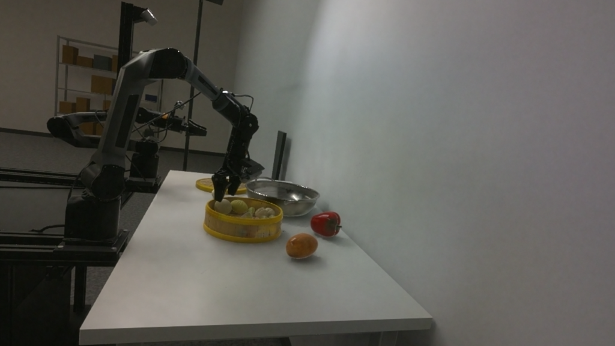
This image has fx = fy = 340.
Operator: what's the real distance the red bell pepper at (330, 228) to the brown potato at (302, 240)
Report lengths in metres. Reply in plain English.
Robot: I get 0.19 metres.
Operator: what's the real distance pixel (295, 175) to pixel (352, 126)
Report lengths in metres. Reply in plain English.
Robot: I get 0.68 metres.
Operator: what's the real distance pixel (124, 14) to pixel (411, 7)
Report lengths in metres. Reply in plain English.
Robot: I get 0.77 metres.
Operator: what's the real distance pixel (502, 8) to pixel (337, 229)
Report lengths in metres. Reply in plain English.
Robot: I get 0.67 metres.
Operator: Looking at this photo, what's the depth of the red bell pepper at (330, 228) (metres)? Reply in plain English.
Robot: I'd say 0.98 metres.
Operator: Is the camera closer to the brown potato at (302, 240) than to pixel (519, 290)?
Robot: No
